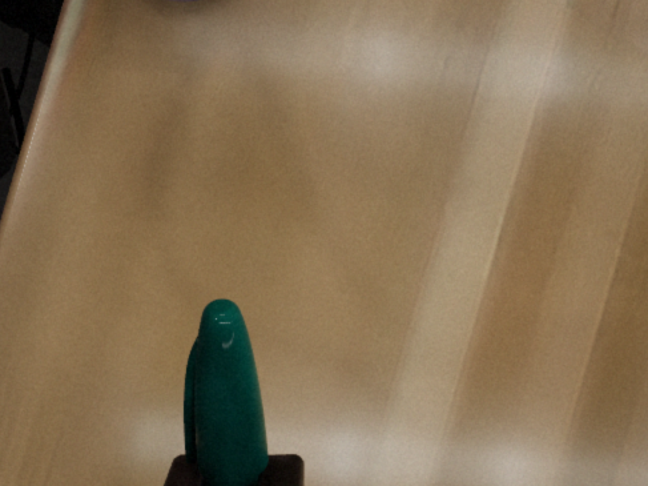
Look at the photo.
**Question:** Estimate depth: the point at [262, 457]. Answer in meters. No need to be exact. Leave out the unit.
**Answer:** 0.13

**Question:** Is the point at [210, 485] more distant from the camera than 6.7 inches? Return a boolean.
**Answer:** false

